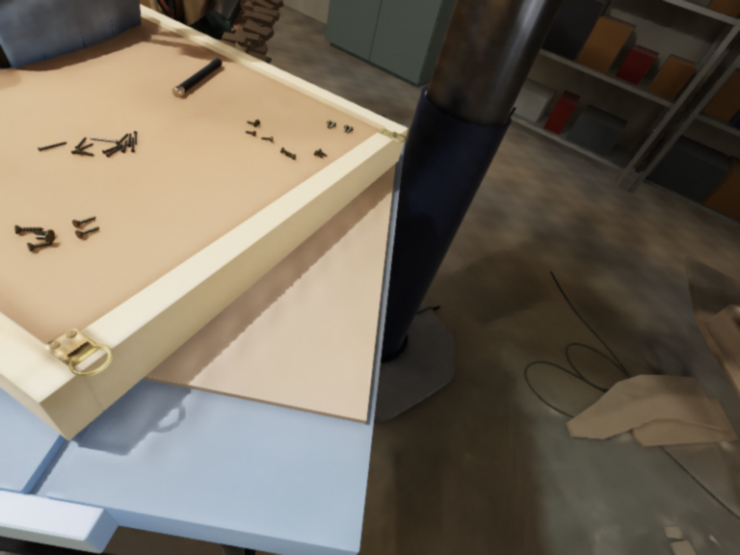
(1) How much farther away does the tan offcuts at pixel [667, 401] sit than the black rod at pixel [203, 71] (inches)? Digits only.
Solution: 37
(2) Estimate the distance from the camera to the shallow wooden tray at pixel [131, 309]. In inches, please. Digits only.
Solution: 8
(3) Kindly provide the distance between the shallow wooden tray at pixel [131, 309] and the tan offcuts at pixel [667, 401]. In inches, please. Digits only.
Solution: 66
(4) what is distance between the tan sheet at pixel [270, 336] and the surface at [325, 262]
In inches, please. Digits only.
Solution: 3
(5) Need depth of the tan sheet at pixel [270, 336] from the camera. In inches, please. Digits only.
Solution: 11
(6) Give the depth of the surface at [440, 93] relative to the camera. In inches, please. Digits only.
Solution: 27
